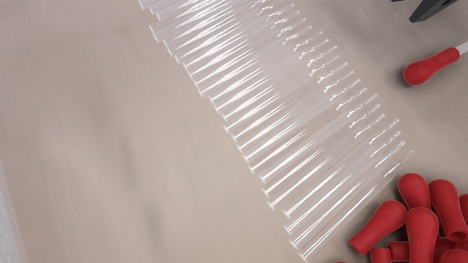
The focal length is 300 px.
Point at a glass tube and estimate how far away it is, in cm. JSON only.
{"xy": [264, 129], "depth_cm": 19.5}
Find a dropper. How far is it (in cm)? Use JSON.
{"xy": [414, 72], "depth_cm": 19.2}
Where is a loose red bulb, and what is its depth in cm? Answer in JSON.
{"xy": [424, 229], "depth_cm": 15.4}
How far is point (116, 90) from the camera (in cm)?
22.3
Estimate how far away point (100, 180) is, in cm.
20.3
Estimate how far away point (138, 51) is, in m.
0.23
